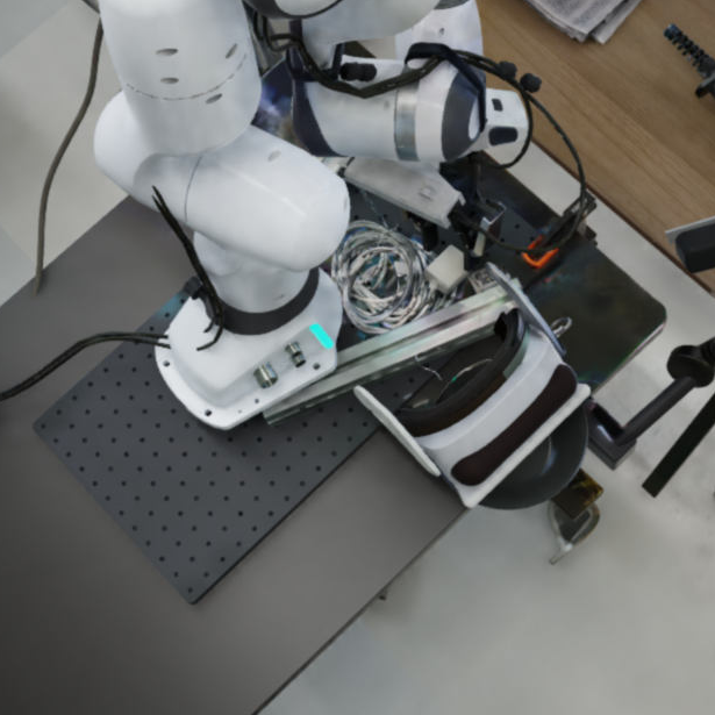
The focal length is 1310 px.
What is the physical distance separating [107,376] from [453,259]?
44.0cm

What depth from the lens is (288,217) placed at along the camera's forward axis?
1.13 metres

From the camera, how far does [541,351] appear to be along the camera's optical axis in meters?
1.40

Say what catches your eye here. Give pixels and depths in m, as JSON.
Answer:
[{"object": "white charger", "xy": [451, 264], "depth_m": 1.539}, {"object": "headset", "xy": [500, 421], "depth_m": 1.388}]

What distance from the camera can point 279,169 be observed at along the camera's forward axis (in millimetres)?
1139

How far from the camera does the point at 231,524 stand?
1496mm

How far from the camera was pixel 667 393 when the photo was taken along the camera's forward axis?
1457mm

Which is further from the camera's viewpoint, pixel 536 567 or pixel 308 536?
pixel 536 567

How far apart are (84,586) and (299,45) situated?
2.302 ft

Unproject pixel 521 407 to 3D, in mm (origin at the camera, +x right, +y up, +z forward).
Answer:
(175, -53, 1396)

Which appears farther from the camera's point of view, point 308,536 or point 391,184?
point 308,536

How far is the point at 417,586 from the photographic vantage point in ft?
7.35

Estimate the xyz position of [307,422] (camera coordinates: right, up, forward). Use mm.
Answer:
(-58, -76, 1527)

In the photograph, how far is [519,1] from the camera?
179.4 cm

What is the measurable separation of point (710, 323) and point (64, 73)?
139.5 centimetres

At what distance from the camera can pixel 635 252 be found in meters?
2.41

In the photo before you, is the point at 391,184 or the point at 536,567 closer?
the point at 391,184

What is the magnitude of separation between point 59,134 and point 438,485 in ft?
4.88
